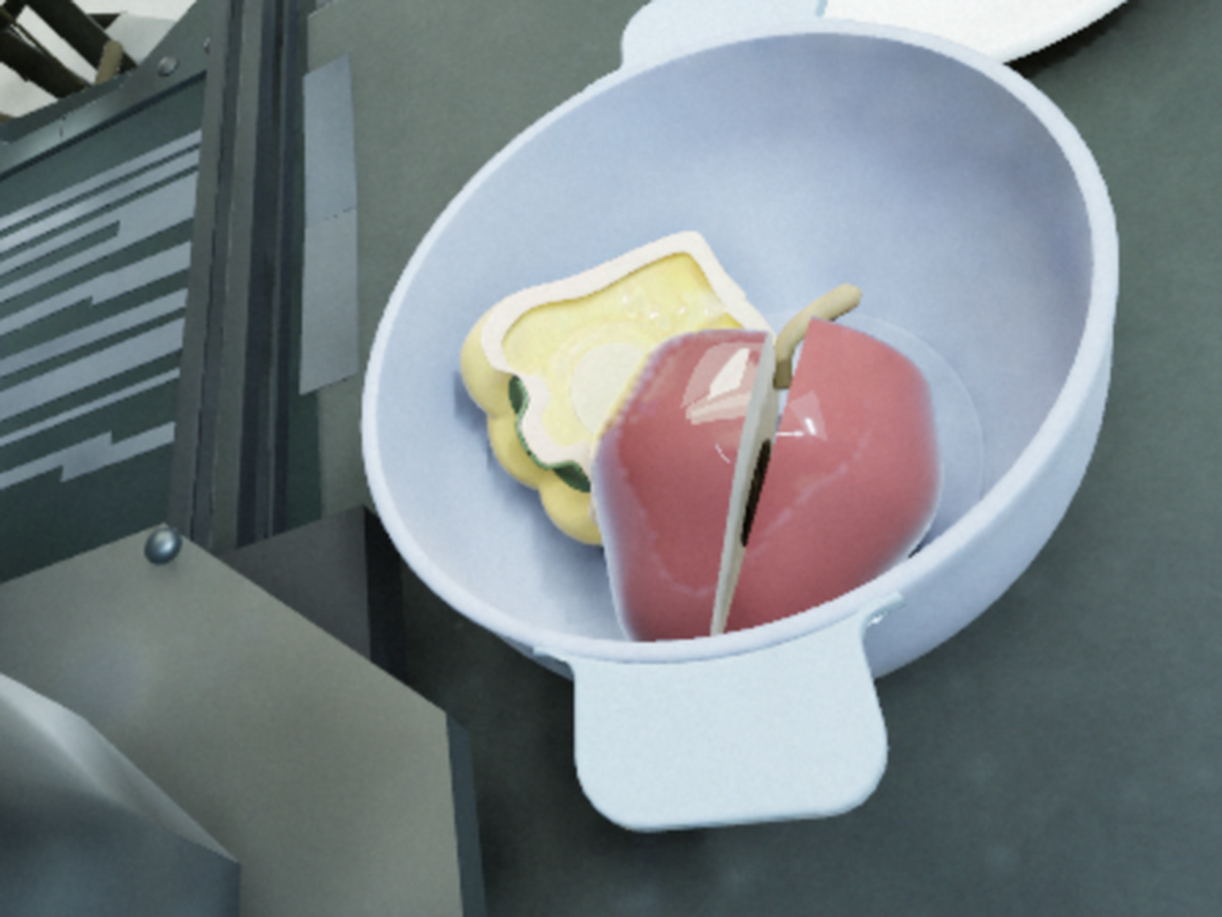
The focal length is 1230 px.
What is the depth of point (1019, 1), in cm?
26.0
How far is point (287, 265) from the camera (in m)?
0.330
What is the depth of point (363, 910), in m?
0.188
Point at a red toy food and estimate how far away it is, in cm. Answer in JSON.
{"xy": [828, 529], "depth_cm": 17.6}
